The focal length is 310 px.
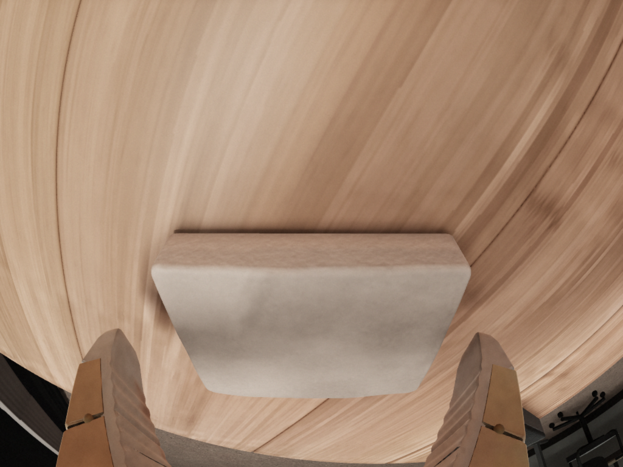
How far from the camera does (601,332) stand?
14.8cm

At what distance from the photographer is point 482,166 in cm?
8.3

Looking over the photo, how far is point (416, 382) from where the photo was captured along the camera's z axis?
11.7 centimetres

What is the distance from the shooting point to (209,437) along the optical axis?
220mm

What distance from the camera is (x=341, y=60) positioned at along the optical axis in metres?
0.067

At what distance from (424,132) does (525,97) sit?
35 mm

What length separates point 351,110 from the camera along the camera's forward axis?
0.075 m

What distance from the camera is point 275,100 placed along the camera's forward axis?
0.073m

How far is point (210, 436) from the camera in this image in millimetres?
219

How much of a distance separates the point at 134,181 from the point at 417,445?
313mm

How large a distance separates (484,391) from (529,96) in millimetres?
85

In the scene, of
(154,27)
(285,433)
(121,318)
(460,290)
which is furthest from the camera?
(285,433)

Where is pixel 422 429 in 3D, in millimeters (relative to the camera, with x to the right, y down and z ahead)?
(92, 162, 210)

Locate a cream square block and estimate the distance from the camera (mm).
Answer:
[236,303], 87 mm

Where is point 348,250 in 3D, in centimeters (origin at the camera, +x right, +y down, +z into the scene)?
(1.0, 0.5, 8.6)

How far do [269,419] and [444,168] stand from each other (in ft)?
0.622

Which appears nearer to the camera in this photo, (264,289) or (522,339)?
(264,289)

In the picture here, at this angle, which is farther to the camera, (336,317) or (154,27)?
(336,317)
